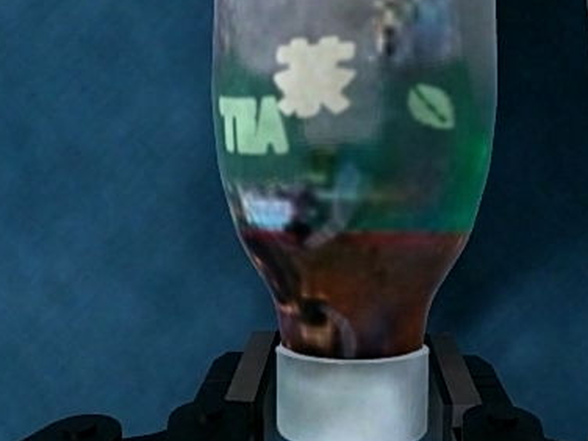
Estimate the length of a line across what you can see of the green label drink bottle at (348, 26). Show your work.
Actual size ≈ 5.1 cm
Opposite edges: (214, 26), (495, 26)
Apparent size = 495 − 214 = 281 px
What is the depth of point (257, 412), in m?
0.118
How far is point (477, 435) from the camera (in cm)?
10.5
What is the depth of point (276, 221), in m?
0.123
